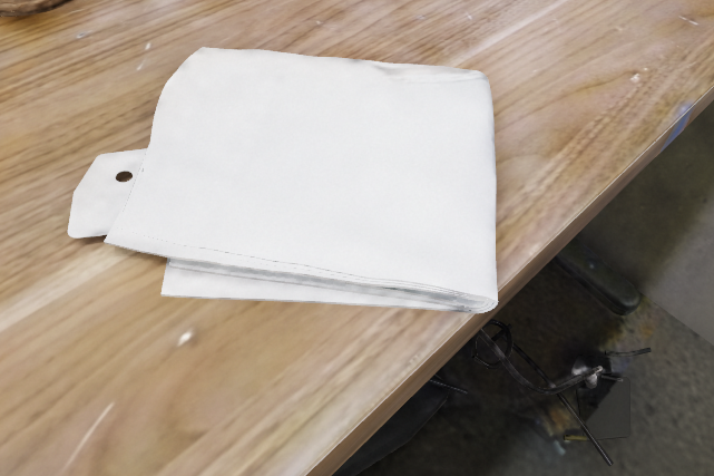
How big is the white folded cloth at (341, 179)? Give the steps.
True span ≈ 17.3 cm
Edge pixels: (90, 166), (495, 188)
Apparent span = √((495 - 90)² + (188 - 166)²) = 406 px
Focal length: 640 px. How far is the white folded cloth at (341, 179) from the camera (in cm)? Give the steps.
Distance = focal length · true span / apparent span = 640 · 17.3 / 406 = 27.3 cm
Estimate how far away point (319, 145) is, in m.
0.285
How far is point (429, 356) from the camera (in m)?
0.237
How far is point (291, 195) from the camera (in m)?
0.266
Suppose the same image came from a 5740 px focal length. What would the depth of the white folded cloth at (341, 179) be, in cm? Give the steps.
Distance = focal length · true span / apparent span = 5740 · 17.3 / 406 = 244.6 cm
